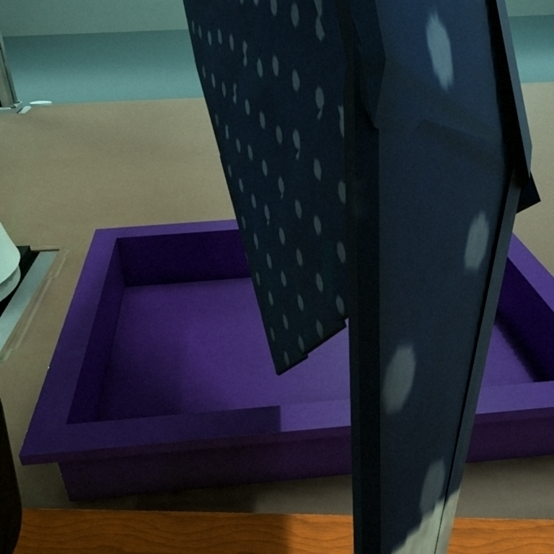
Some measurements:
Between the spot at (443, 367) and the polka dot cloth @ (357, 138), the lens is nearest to the polka dot cloth @ (357, 138).
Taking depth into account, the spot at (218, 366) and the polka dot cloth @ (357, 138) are 44.9 cm apart.
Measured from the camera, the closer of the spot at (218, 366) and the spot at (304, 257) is the spot at (304, 257).
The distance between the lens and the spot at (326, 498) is 39.4 cm.
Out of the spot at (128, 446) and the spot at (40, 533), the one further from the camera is the spot at (128, 446).
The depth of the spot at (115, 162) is 91.4 cm.
